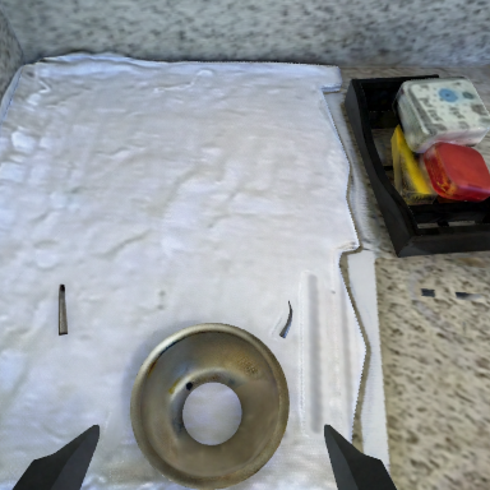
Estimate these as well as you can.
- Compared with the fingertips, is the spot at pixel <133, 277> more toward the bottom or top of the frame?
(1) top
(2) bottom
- 1
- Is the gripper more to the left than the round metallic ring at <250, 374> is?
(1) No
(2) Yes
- 2
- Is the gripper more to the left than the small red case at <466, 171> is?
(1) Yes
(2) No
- 1
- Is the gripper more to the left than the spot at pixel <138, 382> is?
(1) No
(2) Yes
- 1
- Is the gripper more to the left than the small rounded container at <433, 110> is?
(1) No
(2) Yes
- 2
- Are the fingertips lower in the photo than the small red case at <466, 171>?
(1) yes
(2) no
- 1
